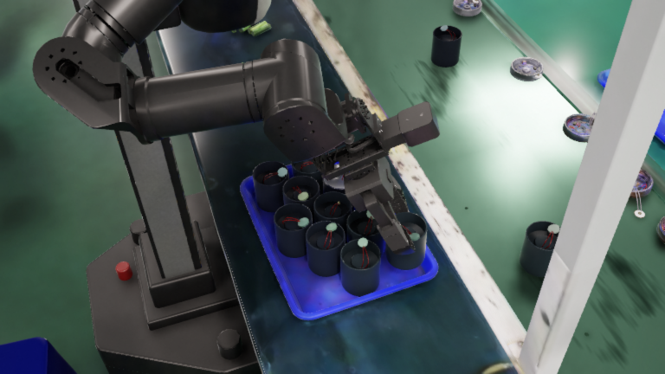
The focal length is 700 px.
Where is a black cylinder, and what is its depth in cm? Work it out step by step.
Position in the image: (289, 228)
Edge pixels: (293, 203), (293, 257)
Size in the image = 257 − 203 = 54 px
Actual size ≈ 9.0 cm
Distance = focal length × actual size / size in the image = 700 × 9.0 / 54 = 116.7 cm
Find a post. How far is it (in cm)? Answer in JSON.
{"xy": [610, 142], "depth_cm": 67.8}
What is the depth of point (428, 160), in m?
1.333
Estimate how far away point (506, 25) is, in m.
1.644
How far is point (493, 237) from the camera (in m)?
1.194
